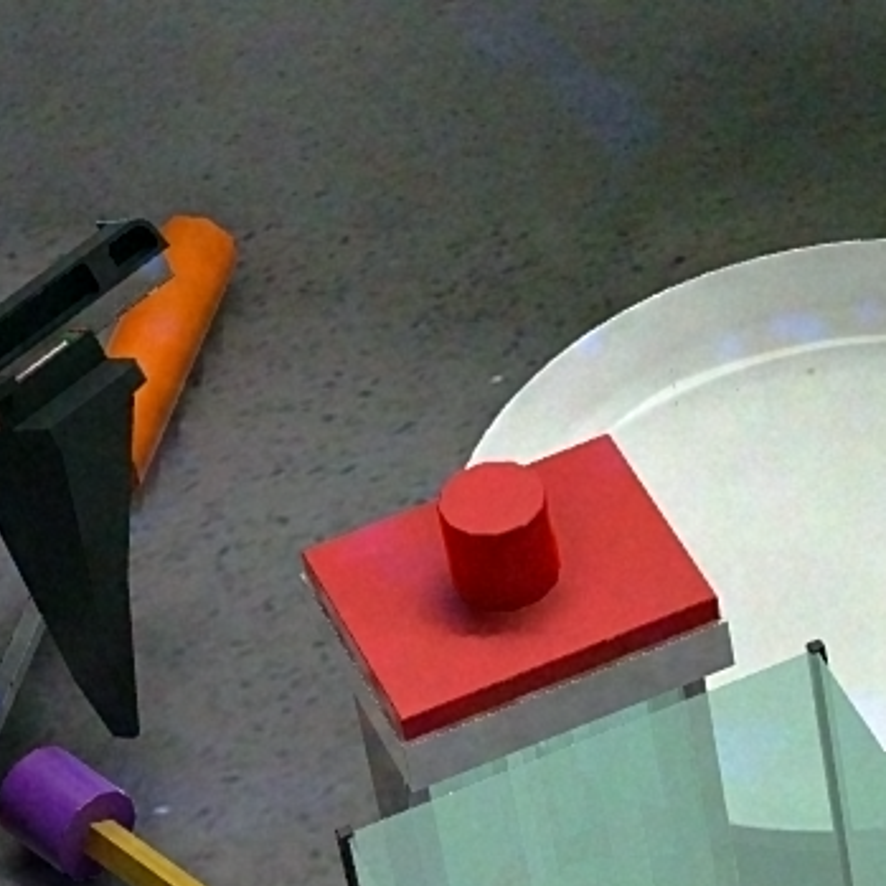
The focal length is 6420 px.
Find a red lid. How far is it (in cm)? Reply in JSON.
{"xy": [559, 590], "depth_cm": 120.4}
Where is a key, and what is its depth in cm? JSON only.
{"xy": [52, 785], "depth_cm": 141.8}
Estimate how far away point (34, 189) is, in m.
1.598
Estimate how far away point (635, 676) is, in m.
1.200
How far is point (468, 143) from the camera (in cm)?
157.7
